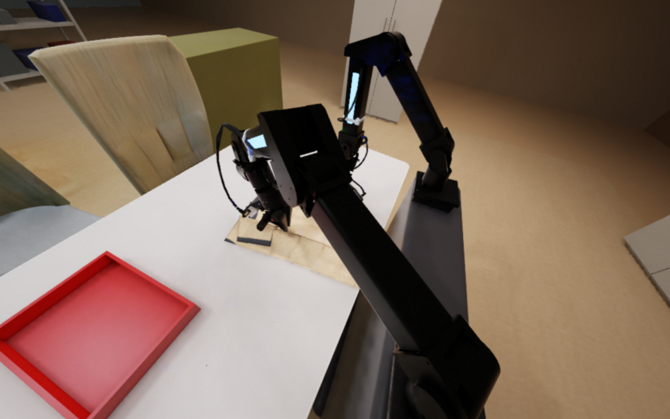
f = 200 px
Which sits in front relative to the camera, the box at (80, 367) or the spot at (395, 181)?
The box at (80, 367).
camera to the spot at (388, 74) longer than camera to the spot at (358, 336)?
No.
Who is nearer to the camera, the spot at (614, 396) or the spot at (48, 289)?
The spot at (48, 289).
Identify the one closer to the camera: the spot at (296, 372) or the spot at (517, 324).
The spot at (296, 372).
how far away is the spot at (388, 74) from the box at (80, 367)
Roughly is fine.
About 87 centimeters.
